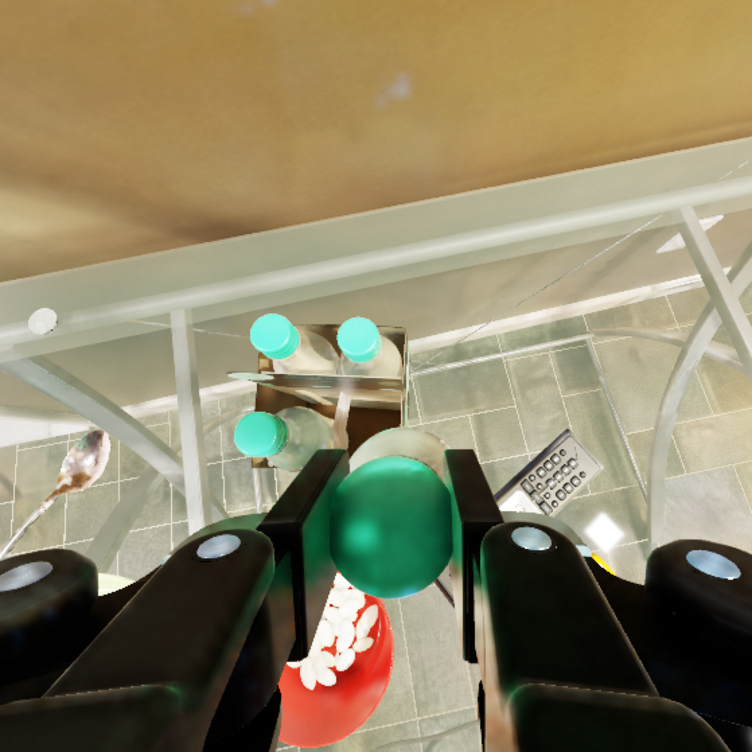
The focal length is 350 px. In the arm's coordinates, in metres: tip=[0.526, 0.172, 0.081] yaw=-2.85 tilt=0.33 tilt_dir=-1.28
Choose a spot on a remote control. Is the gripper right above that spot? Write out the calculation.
Remote control: at (548, 479)
Spot straight below the gripper: (408, 468)
Gap right in the image ≈ 0.128 m
Gap up in the image ≈ -0.014 m
Image right, in the arm's axes = (cos(yaw), sin(yaw)) = (cos(-2.85), sin(-2.85)) = (-0.958, -0.287)
Image up, in the arm's axes = (-sin(yaw), cos(yaw)) = (0.287, -0.958)
Move = gap right · image right + gap up · image up = 0.128 · (-0.958, -0.287) + (-0.014) · (0.287, -0.958) = (-0.127, -0.023) m
New position = tip + move = (0.526, 0.172) + (-0.127, -0.023) = (0.399, 0.149) m
Length of the move = √((-0.127)² + (-0.023)²) = 0.129 m
Lined up (within 0.02 m)? 0.129 ≥ 0.02, so no
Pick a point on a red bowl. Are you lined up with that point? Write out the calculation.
Red bowl: at (345, 706)
Spot straight below the gripper: (408, 468)
Gap right in the image ≈ -0.053 m
Gap up in the image ≈ -0.191 m
Image right, in the arm's axes = (cos(yaw), sin(yaw)) = (cos(-2.85), sin(-2.85)) = (-0.958, -0.287)
Image up, in the arm's axes = (-sin(yaw), cos(yaw)) = (0.287, -0.958)
Move = gap right · image right + gap up · image up = -0.053 · (-0.958, -0.287) + (-0.191) · (0.287, -0.958) = (-0.004, 0.198) m
New position = tip + move = (0.526, 0.172) + (-0.004, 0.198) = (0.522, 0.370) m
Length of the move = √((-0.004)² + 0.198²) = 0.198 m
Lined up (within 0.02 m)? 0.198 ≥ 0.02, so no
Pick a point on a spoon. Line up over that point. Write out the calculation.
Spoon: at (84, 475)
Spot straight below the gripper: (408, 468)
Gap right in the image ≈ -0.329 m
Gap up in the image ≈ -0.012 m
Image right, in the arm's axes = (cos(yaw), sin(yaw)) = (cos(-2.85), sin(-2.85)) = (-0.958, -0.287)
Image up, in the arm's axes = (-sin(yaw), cos(yaw)) = (0.287, -0.958)
Move = gap right · image right + gap up · image up = -0.329 · (-0.958, -0.287) + (-0.012) · (0.287, -0.958) = (0.312, 0.106) m
New position = tip + move = (0.526, 0.172) + (0.312, 0.106) = (0.838, 0.278) m
Length of the move = √(0.312² + 0.106²) = 0.330 m
Lined up already (within 0.02 m)? 0.330 ≥ 0.02, so no
